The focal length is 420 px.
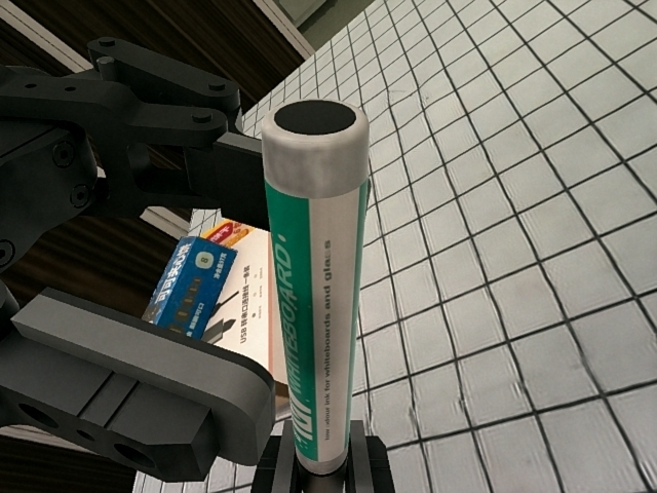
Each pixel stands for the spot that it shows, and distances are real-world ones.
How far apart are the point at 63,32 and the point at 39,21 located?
49 mm

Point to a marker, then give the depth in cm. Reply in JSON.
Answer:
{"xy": [300, 172], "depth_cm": 5.5}

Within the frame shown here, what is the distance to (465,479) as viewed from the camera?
0.846 feet

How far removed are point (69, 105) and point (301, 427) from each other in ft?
0.308

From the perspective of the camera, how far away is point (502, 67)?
426mm

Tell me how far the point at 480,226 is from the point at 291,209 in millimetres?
314

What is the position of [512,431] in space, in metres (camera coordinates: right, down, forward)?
(0.112, 0.112, 0.254)

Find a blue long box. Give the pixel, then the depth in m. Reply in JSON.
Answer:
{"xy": [184, 279], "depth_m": 0.456}

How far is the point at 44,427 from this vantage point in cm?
6.4

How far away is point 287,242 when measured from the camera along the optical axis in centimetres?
6.5

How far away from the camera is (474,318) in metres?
0.307

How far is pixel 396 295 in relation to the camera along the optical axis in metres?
0.366

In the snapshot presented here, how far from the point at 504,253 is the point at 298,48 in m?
1.255

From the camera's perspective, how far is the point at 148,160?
0.118m

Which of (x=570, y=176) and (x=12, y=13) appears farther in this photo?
(x=12, y=13)

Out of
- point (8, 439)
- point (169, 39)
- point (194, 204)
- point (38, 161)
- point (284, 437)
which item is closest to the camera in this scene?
point (38, 161)

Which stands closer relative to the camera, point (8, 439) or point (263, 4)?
point (8, 439)

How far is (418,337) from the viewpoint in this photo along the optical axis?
13.01 inches

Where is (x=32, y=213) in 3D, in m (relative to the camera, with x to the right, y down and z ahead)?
(-0.068, -0.008, 0.097)
